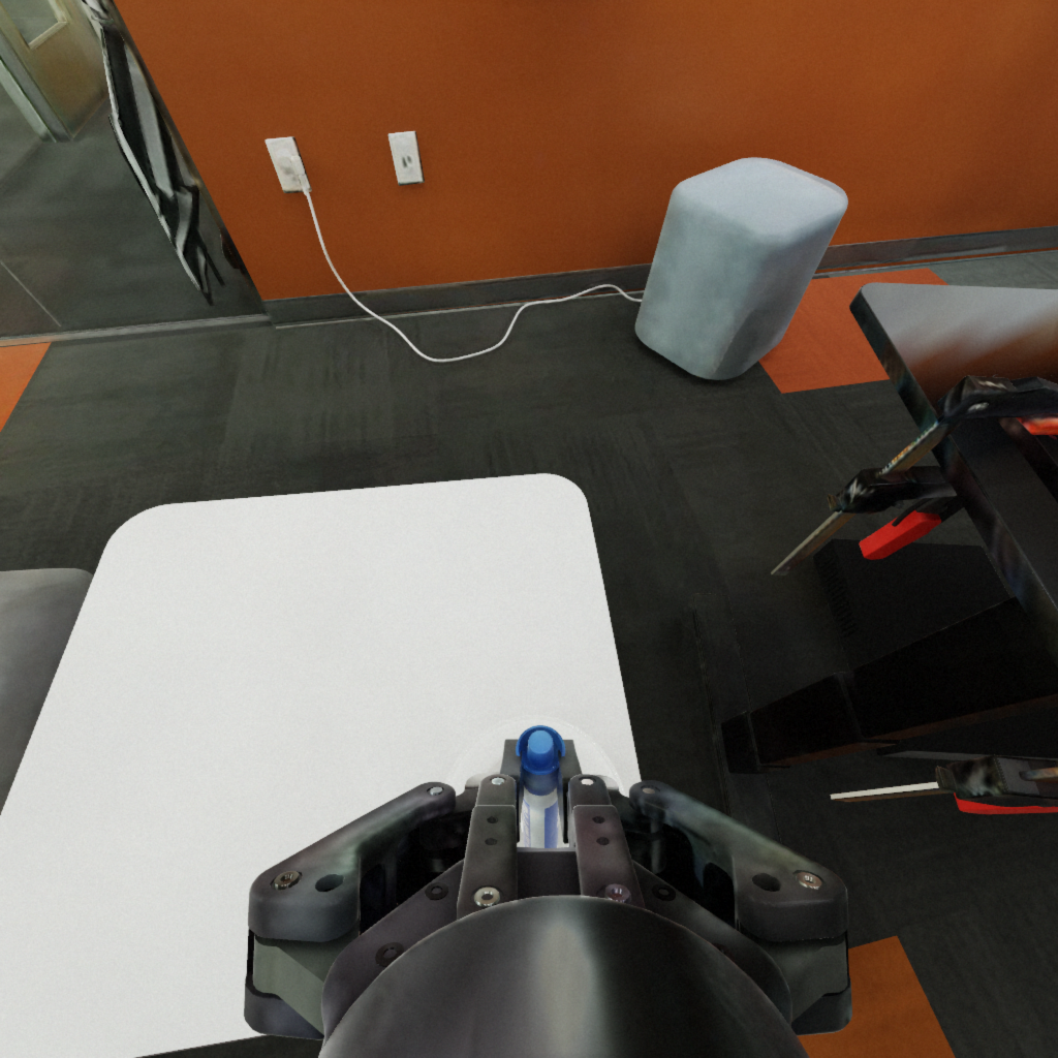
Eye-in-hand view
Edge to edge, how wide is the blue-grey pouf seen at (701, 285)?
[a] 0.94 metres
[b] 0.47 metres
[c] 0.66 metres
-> b
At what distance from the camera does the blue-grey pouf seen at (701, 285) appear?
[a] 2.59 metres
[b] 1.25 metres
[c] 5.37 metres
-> b
